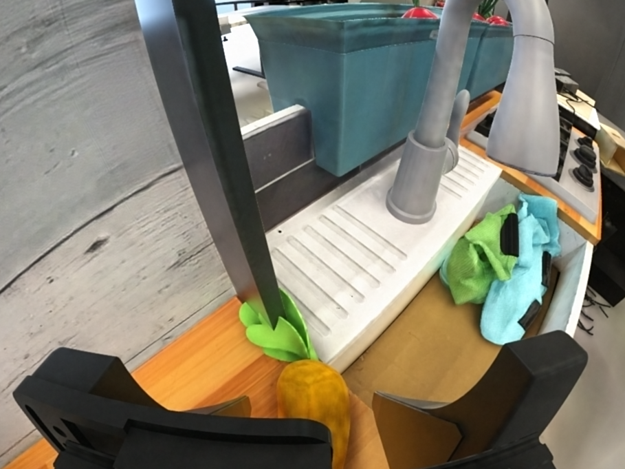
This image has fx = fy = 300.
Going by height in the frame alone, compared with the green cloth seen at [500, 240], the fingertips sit lower.
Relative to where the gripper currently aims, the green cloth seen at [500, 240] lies 19.9 centimetres right and 4.2 centimetres up.
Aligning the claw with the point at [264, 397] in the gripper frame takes 2.9 centimetres left and 2.1 centimetres down.
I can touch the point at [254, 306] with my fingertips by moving 3.5 centimetres left, 2.6 centimetres up and 5.6 centimetres forward.
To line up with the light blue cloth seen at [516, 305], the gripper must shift right.
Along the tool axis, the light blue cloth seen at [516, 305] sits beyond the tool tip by 12.1 centimetres.
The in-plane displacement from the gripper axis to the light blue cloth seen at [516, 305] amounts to 23.5 centimetres right and 2.9 centimetres down.
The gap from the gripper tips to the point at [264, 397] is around 4.1 centimetres.
